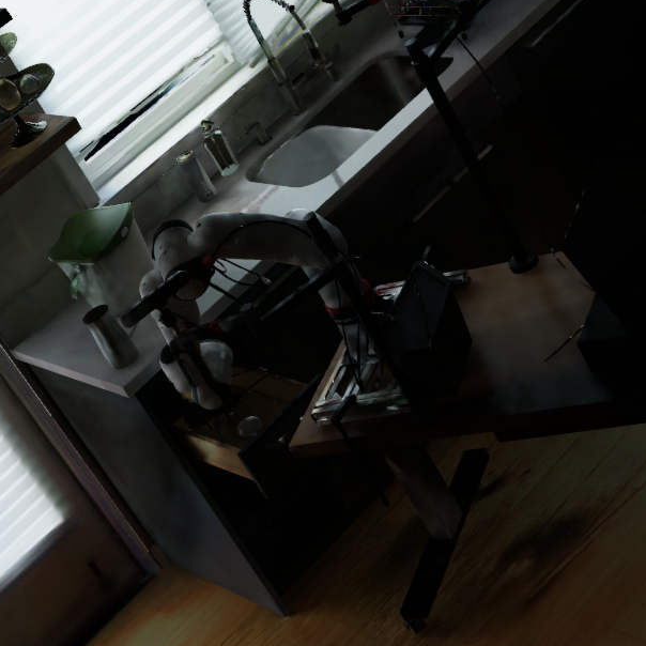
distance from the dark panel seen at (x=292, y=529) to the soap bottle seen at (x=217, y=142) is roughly 1.18 m
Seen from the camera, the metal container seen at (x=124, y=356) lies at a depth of 4.39 m.
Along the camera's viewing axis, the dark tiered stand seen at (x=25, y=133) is 4.51 m out.
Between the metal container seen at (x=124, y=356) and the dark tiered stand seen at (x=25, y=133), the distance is 0.67 m.
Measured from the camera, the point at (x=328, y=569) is 4.86 m away.
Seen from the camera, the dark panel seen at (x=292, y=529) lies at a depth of 4.75 m.
